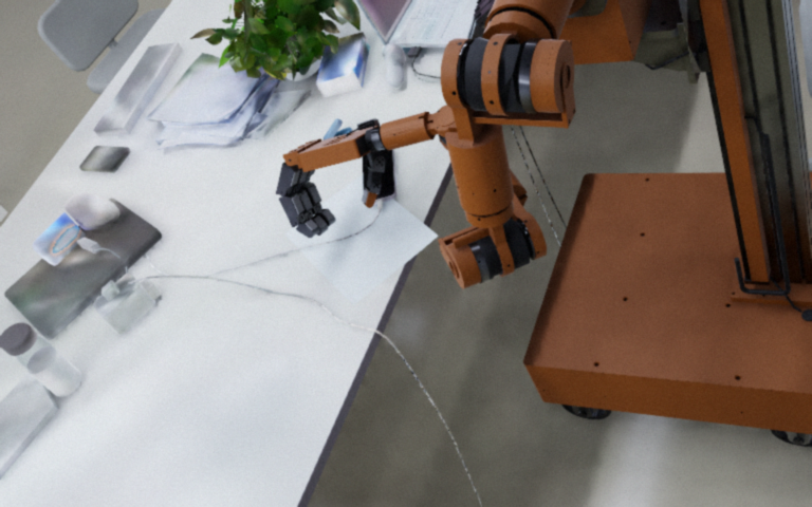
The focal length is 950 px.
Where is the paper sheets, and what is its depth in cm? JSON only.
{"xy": [261, 92], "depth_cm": 233.7}
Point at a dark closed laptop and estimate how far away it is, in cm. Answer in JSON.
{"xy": [48, 284], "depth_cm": 214.5}
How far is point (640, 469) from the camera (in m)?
2.16
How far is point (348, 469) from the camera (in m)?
2.47
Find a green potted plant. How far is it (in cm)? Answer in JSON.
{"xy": [299, 38], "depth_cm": 214.7}
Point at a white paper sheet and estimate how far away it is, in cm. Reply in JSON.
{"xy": [401, 241], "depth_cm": 183.6}
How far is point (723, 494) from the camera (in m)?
2.05
